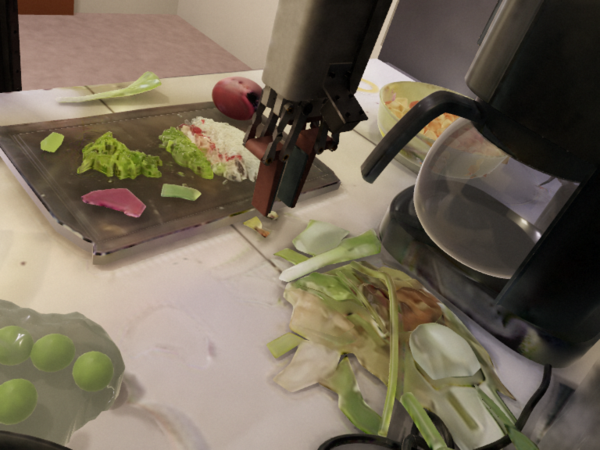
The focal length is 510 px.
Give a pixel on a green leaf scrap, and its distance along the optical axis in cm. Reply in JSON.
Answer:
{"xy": [360, 412], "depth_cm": 37.4}

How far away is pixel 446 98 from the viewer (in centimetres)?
45.1

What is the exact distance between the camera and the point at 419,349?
1.363 ft

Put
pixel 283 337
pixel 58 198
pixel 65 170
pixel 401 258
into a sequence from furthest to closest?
pixel 401 258 > pixel 65 170 > pixel 58 198 > pixel 283 337

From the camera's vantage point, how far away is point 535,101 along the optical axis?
1.307 feet

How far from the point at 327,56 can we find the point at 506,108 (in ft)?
0.52

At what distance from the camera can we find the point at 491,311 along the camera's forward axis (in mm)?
478

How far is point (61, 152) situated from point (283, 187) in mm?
223

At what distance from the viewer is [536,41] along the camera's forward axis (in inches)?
15.27

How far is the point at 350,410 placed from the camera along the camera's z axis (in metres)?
0.37

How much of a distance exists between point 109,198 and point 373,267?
0.26 metres

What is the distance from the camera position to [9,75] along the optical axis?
3.365ft

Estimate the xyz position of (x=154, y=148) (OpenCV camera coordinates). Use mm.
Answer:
(-159, -84, 554)

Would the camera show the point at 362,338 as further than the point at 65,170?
No

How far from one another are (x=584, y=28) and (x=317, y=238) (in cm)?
28.5

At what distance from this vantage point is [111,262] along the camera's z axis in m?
0.42

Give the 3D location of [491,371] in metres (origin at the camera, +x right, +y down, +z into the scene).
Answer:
(0.167, 0.128, 0.443)

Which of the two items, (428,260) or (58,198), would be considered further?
(428,260)

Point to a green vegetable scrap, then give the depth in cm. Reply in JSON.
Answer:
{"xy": [339, 292], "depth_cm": 44.7}
